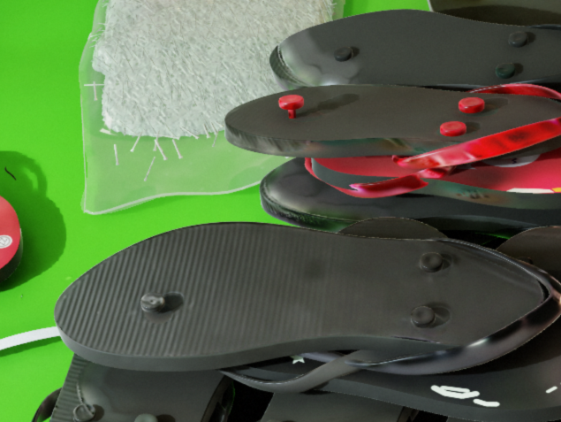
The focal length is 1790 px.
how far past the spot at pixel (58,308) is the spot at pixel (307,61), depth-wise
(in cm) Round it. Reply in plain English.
Roughly 17 centimetres.

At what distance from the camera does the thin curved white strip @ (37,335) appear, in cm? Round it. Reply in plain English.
Around 86 centimetres.

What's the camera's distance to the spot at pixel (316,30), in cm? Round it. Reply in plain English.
95 centimetres.

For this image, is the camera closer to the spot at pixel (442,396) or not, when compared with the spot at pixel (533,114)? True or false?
True

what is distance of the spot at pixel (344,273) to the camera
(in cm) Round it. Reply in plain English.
It's about 75 centimetres away.

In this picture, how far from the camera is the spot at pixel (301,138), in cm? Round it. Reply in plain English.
84 centimetres from the camera.

